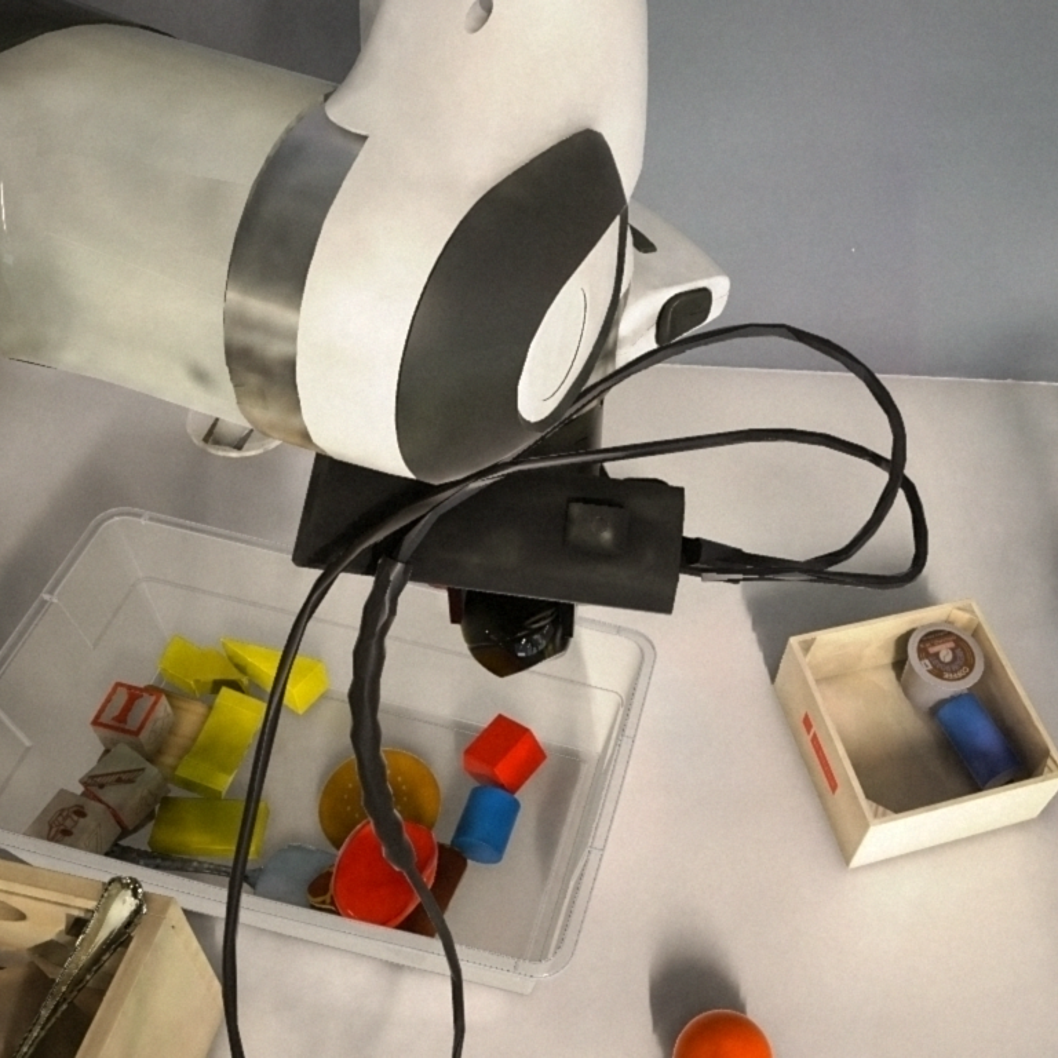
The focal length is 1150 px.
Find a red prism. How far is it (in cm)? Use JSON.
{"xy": [506, 748], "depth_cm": 67.8}
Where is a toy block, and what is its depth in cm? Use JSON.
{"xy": [142, 711], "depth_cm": 66.9}
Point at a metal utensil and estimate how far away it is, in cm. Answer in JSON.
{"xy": [121, 915], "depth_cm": 49.6}
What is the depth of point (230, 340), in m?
0.277
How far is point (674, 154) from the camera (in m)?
0.797
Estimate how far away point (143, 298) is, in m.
0.279
